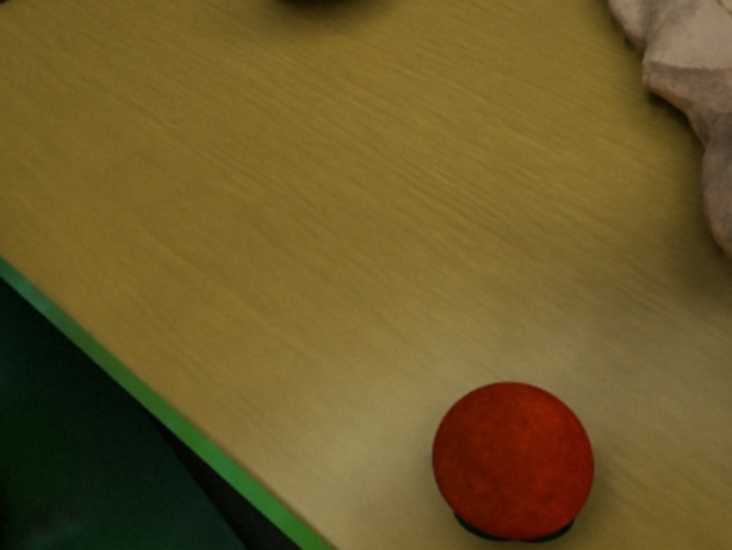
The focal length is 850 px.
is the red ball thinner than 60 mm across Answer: Yep
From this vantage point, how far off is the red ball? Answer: Roughly 228 mm
